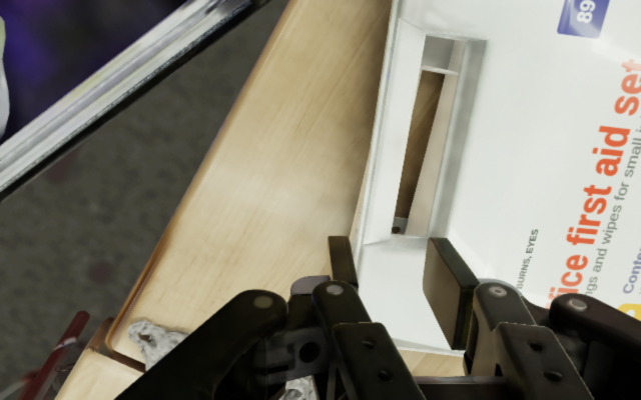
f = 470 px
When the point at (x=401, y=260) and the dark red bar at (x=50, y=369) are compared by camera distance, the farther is the dark red bar at (x=50, y=369).
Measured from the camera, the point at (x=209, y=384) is 9 cm away.
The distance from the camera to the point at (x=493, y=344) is 10 cm.
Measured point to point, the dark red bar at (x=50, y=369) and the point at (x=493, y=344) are 126 cm apart.
